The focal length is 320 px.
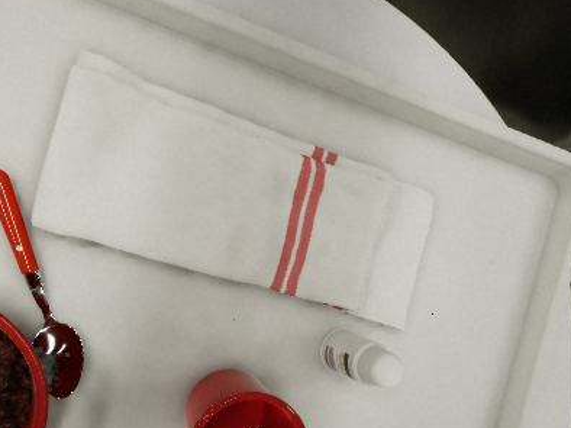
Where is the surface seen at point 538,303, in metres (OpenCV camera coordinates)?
(0.252, 0.109, 0.406)

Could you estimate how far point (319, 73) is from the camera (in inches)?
13.44

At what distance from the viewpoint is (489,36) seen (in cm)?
156.1

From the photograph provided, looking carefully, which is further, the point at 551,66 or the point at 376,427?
the point at 551,66

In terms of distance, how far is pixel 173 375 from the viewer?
254 millimetres

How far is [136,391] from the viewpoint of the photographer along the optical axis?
0.782 ft

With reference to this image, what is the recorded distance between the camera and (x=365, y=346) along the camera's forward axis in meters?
0.277

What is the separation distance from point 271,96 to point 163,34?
0.110 meters

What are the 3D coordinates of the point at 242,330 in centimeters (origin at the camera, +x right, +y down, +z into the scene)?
(-4.4, 11.3, 28.7)

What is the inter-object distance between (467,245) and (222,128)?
0.928 feet

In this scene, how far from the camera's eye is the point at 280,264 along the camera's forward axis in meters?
0.300

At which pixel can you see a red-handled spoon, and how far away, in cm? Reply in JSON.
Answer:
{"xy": [65, 343], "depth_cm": 22.1}

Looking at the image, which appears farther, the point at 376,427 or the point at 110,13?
the point at 376,427

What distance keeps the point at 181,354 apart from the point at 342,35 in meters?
0.343

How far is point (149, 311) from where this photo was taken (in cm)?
25.7

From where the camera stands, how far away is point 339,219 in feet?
1.085

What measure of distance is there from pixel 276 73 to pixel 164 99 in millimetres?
109
